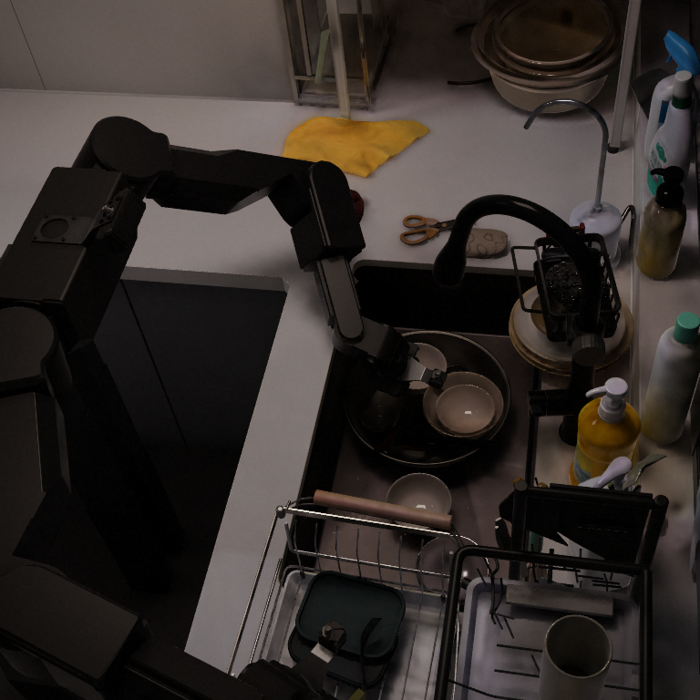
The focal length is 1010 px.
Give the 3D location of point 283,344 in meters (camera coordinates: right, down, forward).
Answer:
(-0.121, -0.011, 1.819)

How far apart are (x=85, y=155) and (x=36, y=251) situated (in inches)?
8.32

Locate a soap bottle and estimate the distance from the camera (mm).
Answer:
[653,239], 1633 mm

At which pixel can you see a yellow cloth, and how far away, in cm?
(308,144), 215.1 cm

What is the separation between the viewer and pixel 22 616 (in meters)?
1.067

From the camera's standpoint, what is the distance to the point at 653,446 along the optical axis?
149.6 centimetres

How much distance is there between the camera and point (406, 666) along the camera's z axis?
55.29 inches

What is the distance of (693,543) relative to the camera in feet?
4.436

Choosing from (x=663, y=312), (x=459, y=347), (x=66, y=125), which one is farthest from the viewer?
(x=66, y=125)

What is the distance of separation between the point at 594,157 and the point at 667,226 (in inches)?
19.23

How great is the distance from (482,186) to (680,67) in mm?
454

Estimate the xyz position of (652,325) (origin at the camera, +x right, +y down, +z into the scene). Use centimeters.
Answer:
(49.0, -3.9, 163.8)

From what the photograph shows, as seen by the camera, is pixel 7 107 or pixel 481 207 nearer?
pixel 481 207

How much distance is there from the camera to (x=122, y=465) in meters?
1.970

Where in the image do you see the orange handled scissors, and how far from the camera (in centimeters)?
(430, 222), 196.6 centimeters

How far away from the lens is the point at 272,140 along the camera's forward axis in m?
2.181

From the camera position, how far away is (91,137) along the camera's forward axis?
1.514 meters

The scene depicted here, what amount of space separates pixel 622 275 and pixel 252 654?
968 mm

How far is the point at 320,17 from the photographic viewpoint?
2421mm

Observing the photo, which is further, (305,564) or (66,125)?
(66,125)
